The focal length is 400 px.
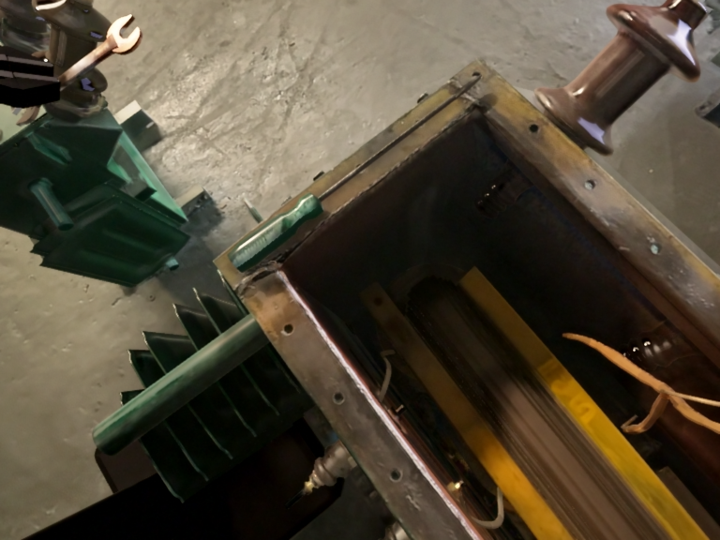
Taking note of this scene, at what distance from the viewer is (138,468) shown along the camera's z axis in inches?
46.36

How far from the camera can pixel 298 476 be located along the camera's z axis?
113.8 centimetres

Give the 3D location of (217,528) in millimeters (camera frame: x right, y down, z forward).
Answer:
(-404, 735, 1125)

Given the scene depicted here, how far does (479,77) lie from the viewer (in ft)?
1.615

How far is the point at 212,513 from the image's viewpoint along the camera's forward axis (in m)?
1.135

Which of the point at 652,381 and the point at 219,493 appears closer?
the point at 652,381

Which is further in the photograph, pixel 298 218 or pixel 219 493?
pixel 219 493

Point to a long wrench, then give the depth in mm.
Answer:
(82, 67), 440 mm

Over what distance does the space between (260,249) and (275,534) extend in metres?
1.017

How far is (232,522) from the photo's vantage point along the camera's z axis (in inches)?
44.31

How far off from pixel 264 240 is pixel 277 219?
0.028m

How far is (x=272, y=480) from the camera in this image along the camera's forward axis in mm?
1141

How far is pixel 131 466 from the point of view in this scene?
1180mm

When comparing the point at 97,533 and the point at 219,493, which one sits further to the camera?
the point at 219,493

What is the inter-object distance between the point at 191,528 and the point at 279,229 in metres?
1.107

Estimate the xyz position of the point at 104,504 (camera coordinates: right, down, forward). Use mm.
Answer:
(-503, 462, 778)

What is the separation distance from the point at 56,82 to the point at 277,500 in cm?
111.3

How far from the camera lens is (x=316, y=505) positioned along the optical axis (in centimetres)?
111.8

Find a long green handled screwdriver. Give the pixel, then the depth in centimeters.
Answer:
(253, 253), 45.3 centimeters
